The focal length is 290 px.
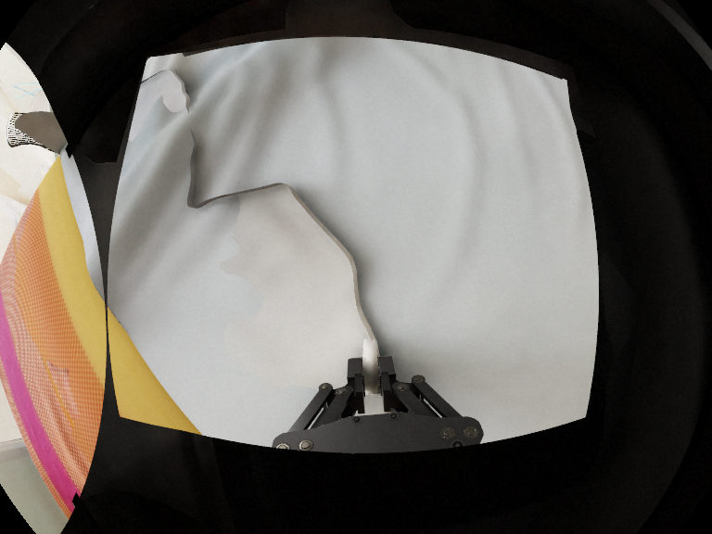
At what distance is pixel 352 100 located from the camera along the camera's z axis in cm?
21.8

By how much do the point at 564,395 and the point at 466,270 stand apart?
0.428 ft

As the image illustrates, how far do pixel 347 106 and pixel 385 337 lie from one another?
0.615ft

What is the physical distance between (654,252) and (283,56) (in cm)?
30.5

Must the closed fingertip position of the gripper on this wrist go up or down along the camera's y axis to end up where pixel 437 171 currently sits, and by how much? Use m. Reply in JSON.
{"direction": "up", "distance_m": 0.129}

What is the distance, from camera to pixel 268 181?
8.03 inches

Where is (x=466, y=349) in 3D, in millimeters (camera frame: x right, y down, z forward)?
(74, 55, 176)

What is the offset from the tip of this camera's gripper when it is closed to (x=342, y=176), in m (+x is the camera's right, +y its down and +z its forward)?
(-0.018, -0.124, 0.030)

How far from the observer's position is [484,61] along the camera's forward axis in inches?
9.08

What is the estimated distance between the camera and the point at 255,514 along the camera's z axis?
0.015m

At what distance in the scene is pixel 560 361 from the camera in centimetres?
17.1

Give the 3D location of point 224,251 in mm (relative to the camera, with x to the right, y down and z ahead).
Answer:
(-94, -11, 191)

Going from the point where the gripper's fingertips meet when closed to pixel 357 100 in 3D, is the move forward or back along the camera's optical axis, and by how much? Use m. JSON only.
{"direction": "forward", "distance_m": 0.046}

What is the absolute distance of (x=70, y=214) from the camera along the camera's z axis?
0.211m

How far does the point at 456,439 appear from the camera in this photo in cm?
9.8

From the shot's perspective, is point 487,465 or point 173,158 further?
point 173,158

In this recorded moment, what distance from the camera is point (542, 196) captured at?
19.8 cm

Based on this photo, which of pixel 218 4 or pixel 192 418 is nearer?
pixel 218 4

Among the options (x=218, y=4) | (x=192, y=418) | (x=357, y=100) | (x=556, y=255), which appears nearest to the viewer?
(x=218, y=4)

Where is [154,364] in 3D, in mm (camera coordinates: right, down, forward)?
(-156, 76, 175)

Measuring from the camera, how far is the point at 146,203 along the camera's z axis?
191 mm

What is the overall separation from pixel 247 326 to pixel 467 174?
0.194 m

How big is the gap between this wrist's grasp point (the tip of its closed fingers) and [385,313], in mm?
31

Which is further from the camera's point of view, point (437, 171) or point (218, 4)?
point (437, 171)

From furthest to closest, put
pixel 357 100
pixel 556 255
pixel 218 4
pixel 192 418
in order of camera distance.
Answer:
1. pixel 357 100
2. pixel 556 255
3. pixel 192 418
4. pixel 218 4

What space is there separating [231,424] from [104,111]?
211 mm

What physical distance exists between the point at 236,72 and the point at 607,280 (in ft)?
0.995
